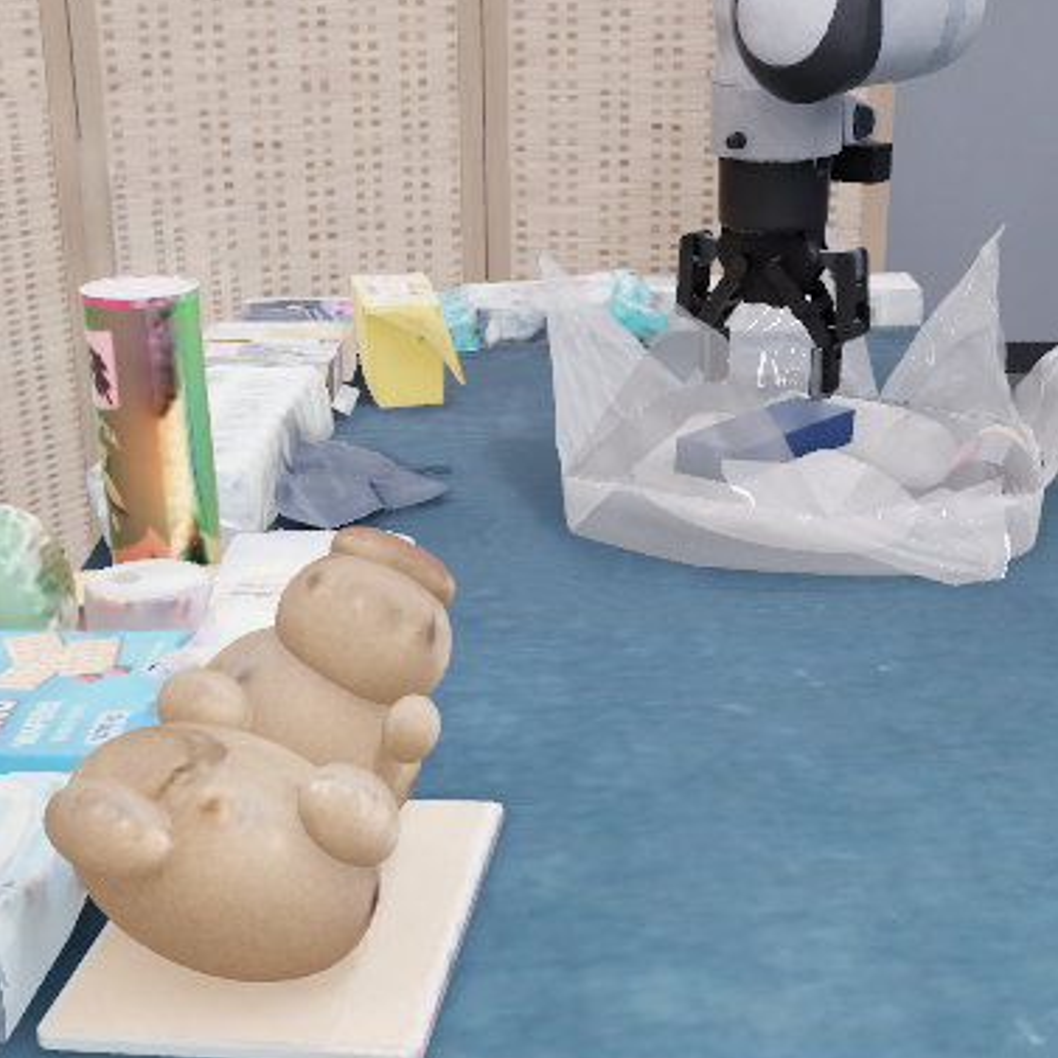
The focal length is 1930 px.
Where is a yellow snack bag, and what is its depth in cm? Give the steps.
Location: (408, 366)
Opposite edges: (359, 344), (448, 332)
Size in pixels = √((448 - 359)² + (344 - 332)²) = 90 px
Physical size ≈ 8.1 cm
Distance = focal length × physical size / size in pixels = 1930 × 8.1 / 90 = 173.7 cm
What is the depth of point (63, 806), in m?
0.74
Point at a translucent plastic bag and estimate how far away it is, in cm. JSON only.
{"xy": [644, 433], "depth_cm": 125.6}
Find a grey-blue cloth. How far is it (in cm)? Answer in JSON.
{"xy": [326, 467], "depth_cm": 145.2}
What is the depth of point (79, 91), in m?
2.08
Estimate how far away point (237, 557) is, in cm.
109.5
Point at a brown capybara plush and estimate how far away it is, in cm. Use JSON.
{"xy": [293, 871], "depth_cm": 73.5}
